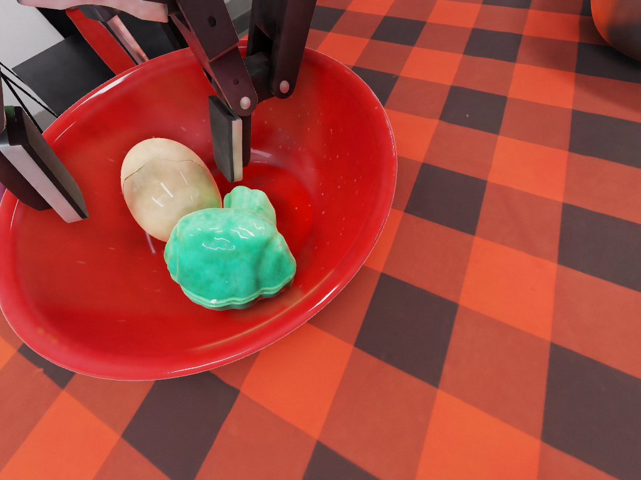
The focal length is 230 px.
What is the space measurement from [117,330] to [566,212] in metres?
0.225

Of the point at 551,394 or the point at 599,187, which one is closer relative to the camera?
the point at 551,394

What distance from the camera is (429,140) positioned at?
0.527ft

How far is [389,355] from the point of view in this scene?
0.111 metres

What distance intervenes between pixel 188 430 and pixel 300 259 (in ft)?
0.307

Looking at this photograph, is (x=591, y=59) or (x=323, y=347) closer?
(x=323, y=347)

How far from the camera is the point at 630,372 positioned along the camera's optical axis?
0.101m

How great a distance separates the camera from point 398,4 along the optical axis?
232 millimetres

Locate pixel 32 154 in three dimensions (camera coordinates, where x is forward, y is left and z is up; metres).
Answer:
(0.072, 0.088, 0.026)

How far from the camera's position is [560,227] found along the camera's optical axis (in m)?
0.128

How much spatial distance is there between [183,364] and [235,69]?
102 mm

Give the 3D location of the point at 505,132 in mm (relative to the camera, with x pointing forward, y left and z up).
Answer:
(158, -125, 73)

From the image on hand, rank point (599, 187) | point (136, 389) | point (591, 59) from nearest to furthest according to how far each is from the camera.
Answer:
point (136, 389) → point (599, 187) → point (591, 59)

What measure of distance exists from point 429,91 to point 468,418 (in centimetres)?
20.8

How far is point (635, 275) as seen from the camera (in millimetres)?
116

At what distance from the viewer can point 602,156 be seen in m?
0.144

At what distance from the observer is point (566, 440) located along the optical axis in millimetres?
94

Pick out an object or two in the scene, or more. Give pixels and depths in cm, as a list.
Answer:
- beige oval food [158,148]: 11.7 cm
- broccoli [217,263]: 8.9 cm
